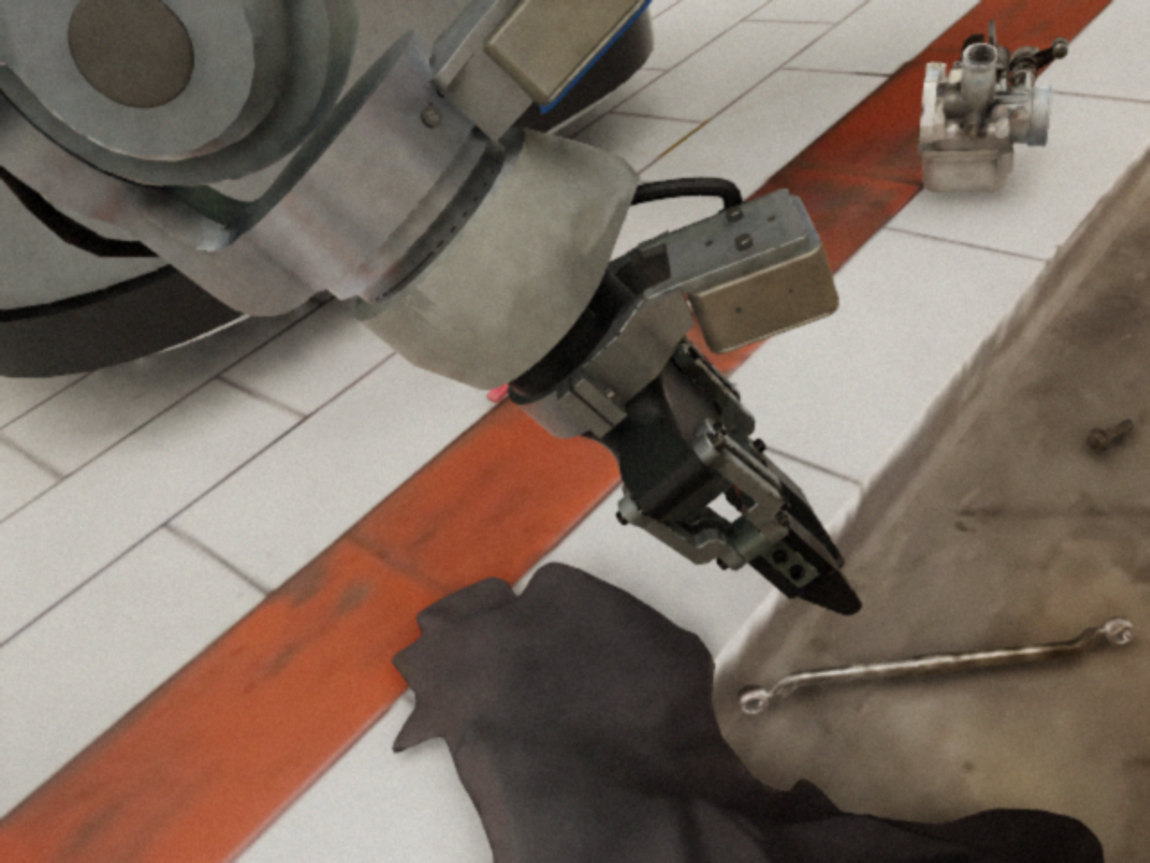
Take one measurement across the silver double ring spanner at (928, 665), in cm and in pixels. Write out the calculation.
Actual span ≈ 16.7 cm
Endpoints: (738, 699), (1133, 629)
Span in pixels = √((1133 - 738)² + (699 - 629)²) = 401 px
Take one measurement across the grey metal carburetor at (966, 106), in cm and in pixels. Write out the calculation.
Actual span ≈ 7.4 cm
Endpoints: (922, 96), (1049, 126)
Span in pixels = √((1049 - 922)² + (126 - 96)²) = 130 px
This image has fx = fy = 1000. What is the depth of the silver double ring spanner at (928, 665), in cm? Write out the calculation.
Distance from the camera = focal length · actual span / span in pixels = 1000 · 16.7 / 401 = 41.6 cm
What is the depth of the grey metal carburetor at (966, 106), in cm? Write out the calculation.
Distance from the camera = focal length · actual span / span in pixels = 1000 · 7.4 / 130 = 56.9 cm
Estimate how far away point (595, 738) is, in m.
0.368
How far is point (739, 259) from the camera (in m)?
0.292
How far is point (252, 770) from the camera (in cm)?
41.1
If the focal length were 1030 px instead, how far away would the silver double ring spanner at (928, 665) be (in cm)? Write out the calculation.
Distance from the camera = focal length · actual span / span in pixels = 1030 · 16.7 / 401 = 42.9 cm
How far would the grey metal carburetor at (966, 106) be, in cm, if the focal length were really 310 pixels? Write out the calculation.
Distance from the camera = focal length · actual span / span in pixels = 310 · 7.4 / 130 = 17.6 cm
